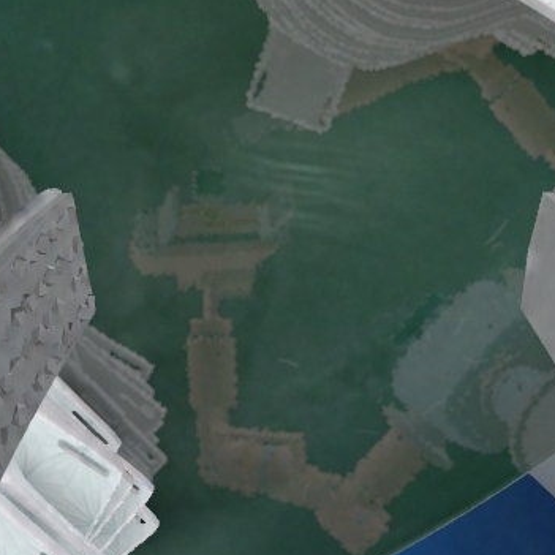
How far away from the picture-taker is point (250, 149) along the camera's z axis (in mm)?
244

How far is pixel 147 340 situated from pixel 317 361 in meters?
0.09

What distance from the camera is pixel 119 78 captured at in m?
0.23

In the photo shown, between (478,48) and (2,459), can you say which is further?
(478,48)

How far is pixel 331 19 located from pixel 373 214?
10.0 cm

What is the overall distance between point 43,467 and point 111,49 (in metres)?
0.19

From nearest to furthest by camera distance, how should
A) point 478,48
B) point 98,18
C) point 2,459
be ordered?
point 2,459 < point 98,18 < point 478,48

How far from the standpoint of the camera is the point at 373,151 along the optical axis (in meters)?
0.25

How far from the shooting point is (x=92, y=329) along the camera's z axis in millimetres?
249

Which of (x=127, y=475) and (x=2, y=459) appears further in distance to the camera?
(x=127, y=475)

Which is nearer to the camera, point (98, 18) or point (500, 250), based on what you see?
point (98, 18)

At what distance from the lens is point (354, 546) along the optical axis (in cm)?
29.1

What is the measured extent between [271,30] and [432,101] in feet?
0.29

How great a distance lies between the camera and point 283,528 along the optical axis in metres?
0.28

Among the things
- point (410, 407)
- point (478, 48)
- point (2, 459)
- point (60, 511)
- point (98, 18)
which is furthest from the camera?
point (410, 407)

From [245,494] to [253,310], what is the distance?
0.345ft

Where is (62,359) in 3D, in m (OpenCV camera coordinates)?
(-0.036, 0.013, 0.083)

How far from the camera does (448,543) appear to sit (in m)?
1.20

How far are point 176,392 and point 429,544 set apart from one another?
1199mm

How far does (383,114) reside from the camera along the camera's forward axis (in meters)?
0.25

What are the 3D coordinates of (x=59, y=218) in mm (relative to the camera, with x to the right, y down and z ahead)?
(-37, -10, 84)

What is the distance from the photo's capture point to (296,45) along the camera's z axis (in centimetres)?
23.8

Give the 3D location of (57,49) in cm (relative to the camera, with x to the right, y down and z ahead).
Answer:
(-10.7, -10.9, 22.4)
